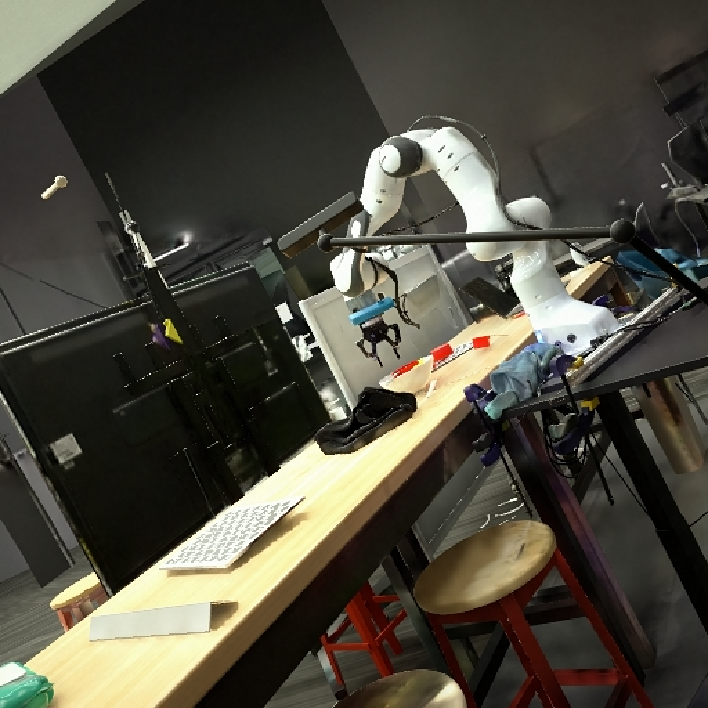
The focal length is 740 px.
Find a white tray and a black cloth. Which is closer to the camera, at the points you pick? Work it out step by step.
White tray: pixel (168, 617), depth ~ 108.3 cm
Black cloth: pixel (390, 412), depth ~ 179.4 cm
Depths: 108.3 < 179.4
Closer to the camera: white tray
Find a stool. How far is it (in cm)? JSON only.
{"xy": [487, 564], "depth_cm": 154.9}
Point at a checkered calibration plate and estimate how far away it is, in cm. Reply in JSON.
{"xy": [203, 552], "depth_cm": 139.4}
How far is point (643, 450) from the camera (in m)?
1.777
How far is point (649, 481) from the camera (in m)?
1.757
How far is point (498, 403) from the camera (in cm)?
162.2
